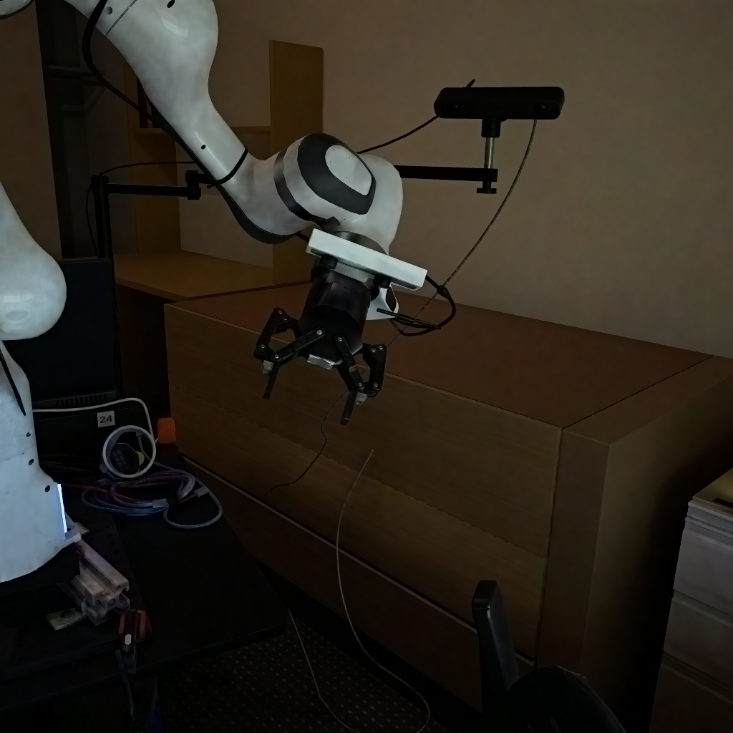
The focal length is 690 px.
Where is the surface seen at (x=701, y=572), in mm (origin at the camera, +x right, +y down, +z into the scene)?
(620, 381, 1286)

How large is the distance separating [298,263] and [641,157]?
52.07 inches

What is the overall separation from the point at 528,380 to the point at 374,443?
38.1cm

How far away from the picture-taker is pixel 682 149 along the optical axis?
173.7 centimetres

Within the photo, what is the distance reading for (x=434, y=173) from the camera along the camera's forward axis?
3.329 feet

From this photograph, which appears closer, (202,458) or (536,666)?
(536,666)

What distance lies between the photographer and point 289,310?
216.3cm

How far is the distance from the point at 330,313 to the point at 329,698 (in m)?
1.27

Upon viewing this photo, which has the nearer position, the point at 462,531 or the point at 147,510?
the point at 147,510

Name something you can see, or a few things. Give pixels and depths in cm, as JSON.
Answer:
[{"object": "black chair", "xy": [498, 696], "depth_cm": 66.8}]

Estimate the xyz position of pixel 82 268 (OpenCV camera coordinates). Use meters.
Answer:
(-0.465, -0.161, 1.137)

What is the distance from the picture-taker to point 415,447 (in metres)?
1.52

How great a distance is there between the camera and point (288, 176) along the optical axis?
2.619 feet

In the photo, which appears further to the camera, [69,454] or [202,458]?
[202,458]

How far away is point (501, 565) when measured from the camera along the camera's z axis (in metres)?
1.41

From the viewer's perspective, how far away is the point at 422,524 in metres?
1.55

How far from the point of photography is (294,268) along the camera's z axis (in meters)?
2.68

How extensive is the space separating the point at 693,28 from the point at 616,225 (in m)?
0.49
